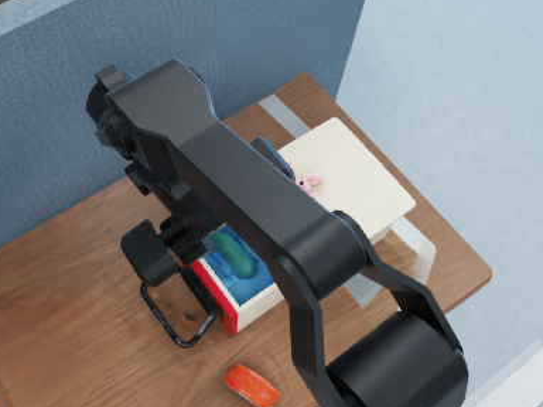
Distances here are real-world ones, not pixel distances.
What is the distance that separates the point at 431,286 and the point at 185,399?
0.341 metres

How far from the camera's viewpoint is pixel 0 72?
0.504 metres

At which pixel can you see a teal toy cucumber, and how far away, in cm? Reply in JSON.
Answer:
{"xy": [239, 266], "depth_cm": 65.4}

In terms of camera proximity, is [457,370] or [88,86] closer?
[457,370]

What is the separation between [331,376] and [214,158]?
0.495ft

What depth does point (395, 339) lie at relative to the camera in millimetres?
313

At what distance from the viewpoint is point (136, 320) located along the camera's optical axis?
0.672m

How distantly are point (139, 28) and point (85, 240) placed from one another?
0.941 feet

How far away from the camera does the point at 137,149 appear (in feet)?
1.321

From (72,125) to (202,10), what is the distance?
192 millimetres

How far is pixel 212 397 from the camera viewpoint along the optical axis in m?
0.638

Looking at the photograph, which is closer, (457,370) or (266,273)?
(457,370)

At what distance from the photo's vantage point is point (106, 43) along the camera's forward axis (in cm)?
56.3

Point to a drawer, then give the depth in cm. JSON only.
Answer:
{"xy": [201, 276], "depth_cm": 61.7}

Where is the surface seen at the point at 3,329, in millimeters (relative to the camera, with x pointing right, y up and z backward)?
(-328, -155, -654)

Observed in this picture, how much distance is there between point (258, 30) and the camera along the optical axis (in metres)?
0.714

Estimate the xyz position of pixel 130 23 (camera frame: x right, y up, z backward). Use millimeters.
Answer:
(-142, 180, -564)

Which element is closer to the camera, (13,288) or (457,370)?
(457,370)

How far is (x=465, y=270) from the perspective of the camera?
2.414 ft
